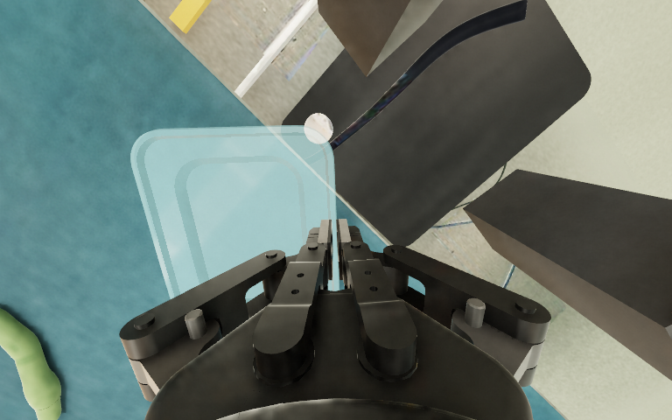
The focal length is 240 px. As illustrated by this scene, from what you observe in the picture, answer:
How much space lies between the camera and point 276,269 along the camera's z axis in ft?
0.339

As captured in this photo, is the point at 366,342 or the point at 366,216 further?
the point at 366,216

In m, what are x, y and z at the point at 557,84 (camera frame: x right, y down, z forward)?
(0.609, -0.345, 0.661)

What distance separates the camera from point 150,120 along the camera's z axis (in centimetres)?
15.9

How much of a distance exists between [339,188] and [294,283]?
0.674m

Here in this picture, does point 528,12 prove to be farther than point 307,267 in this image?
Yes

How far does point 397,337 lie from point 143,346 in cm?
7.0

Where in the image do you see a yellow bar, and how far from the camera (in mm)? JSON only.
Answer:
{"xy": [191, 12], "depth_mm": 705}

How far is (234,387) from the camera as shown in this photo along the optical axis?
5.3cm

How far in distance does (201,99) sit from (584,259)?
449 millimetres

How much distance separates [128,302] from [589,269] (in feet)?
1.611

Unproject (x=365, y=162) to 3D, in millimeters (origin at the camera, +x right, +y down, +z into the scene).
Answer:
(88, -143, 722)

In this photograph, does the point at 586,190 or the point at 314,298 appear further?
the point at 586,190

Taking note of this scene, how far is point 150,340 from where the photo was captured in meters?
0.068

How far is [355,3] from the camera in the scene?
0.953 feet

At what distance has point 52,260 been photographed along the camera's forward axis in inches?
7.50

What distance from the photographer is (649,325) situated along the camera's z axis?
23.7cm

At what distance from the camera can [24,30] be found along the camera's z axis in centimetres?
14.4
